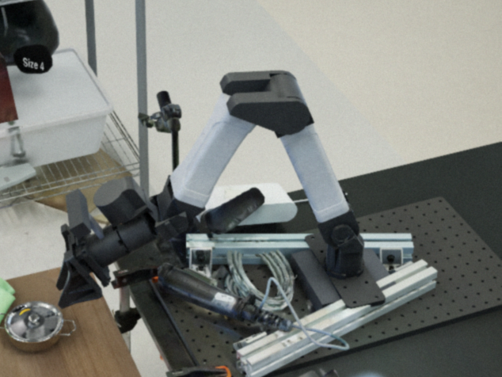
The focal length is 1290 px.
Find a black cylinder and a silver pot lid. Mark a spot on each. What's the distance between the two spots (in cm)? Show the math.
Black cylinder: pixel (202, 295), depth ≈ 215.1 cm
Silver pot lid: pixel (39, 327), depth ≈ 217.0 cm
Offset across the image ≈ 28.1 cm
Depth offset = 217.0 − 215.1 = 1.9 cm
Distance = √(offset across the image² + depth offset²) = √(28.1² + 1.9²) = 28.2 cm
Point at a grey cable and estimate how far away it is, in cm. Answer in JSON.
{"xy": [300, 324], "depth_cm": 204.1}
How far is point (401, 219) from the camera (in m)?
2.392
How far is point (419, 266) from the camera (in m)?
2.223
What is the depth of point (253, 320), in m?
2.110
